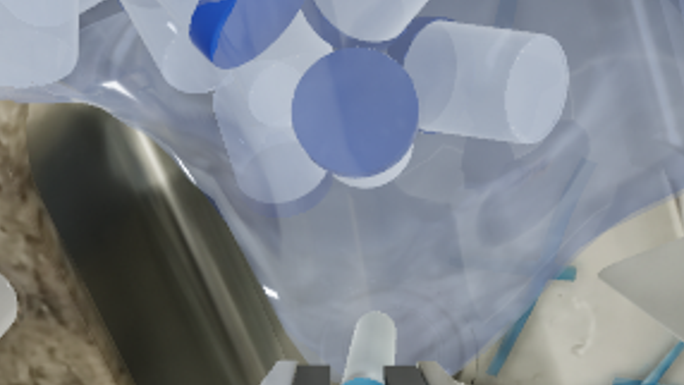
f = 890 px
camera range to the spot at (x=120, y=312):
48.8 cm
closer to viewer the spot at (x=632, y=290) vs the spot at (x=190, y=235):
the spot at (x=632, y=290)
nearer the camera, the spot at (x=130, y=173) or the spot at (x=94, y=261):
the spot at (x=94, y=261)
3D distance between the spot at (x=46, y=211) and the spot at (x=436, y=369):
30.3 cm
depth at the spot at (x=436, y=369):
18.8 cm
